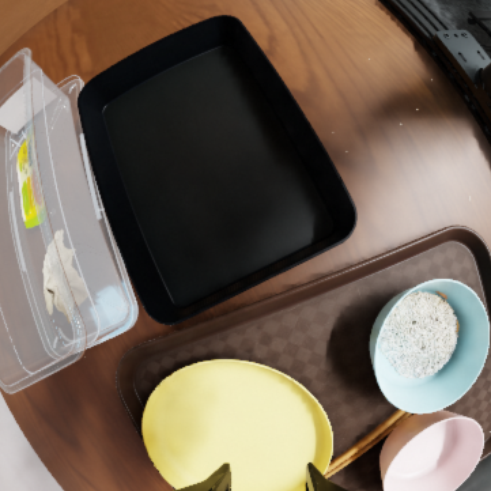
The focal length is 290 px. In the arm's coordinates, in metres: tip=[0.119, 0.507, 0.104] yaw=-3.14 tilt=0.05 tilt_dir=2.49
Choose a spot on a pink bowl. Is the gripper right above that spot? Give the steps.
Pink bowl: pixel (439, 452)
Where the gripper would land: (270, 391)
Offset right in the picture ≈ 0.197 m
Offset up in the picture ≈ -0.103 m
Picture right, in the arm's axes = (cos(yaw), sin(yaw)) = (cos(-3.14), sin(-3.14)) = (-1.000, -0.002)
Picture up, in the arm's axes = (-sin(yaw), cos(yaw)) = (0.002, -1.000)
Move = offset right × picture right + offset up × picture up = 0.197 × (-1.000, -0.002) + (-0.103) × (0.002, -1.000) = (-0.197, 0.103) m
New position = tip + move = (0.119, 0.507) + (-0.197, 0.103) = (-0.078, 0.610) m
Distance to move = √((-0.197)² + 0.103²) = 0.222 m
Lined up (within 0.02 m)? 0.222 ≥ 0.02, so no
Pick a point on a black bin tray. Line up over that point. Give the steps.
Black bin tray: pixel (214, 210)
Where the gripper would land: (270, 391)
Offset right in the picture ≈ -0.051 m
Offset up in the picture ≈ 0.167 m
Picture right, in the arm's axes = (cos(yaw), sin(yaw)) = (cos(-3.14), sin(-3.14)) = (-1.000, -0.002)
Picture up, in the arm's axes = (-sin(yaw), cos(yaw)) = (0.002, -1.000)
Move = offset right × picture right + offset up × picture up = -0.051 × (-1.000, -0.002) + 0.167 × (0.002, -1.000) = (0.051, -0.167) m
New position = tip + move = (0.119, 0.507) + (0.051, -0.167) = (0.170, 0.340) m
Distance to move = √(0.051² + (-0.167)²) = 0.175 m
Lined up already (within 0.02 m)? 0.175 ≥ 0.02, so no
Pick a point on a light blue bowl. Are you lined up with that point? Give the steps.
Light blue bowl: pixel (473, 342)
Where the gripper would land: (270, 391)
Offset right in the picture ≈ 0.194 m
Offset up in the picture ≈ 0.044 m
Picture right, in the arm's axes = (cos(yaw), sin(yaw)) = (cos(-3.14), sin(-3.14)) = (-1.000, -0.002)
Picture up, in the arm's axes = (-sin(yaw), cos(yaw)) = (0.002, -1.000)
Move = offset right × picture right + offset up × picture up = 0.194 × (-1.000, -0.002) + 0.044 × (0.002, -1.000) = (-0.194, -0.044) m
New position = tip + move = (0.119, 0.507) + (-0.194, -0.044) = (-0.075, 0.463) m
Distance to move = √((-0.194)² + (-0.044)²) = 0.199 m
Lined up (within 0.02 m)? 0.199 ≥ 0.02, so no
